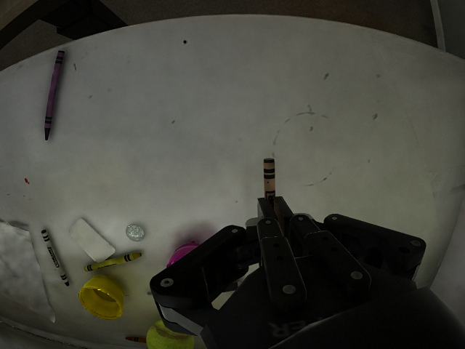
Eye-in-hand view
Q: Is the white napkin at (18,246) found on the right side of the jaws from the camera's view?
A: no
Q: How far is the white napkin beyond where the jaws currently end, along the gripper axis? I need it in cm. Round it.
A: approx. 5 cm
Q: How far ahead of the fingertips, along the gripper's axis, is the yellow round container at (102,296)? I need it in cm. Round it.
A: approx. 5 cm
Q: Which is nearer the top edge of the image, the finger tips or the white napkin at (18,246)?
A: the finger tips
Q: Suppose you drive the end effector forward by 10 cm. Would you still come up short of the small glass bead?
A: no
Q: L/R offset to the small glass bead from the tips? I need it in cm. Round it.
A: left by 13 cm
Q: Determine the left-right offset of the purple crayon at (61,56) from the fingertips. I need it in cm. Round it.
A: left by 19 cm
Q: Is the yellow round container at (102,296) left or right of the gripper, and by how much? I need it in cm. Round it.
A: left by 20 cm
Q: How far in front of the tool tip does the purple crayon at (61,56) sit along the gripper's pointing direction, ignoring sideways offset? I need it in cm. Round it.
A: approx. 4 cm
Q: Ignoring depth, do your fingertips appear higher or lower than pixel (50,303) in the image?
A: higher
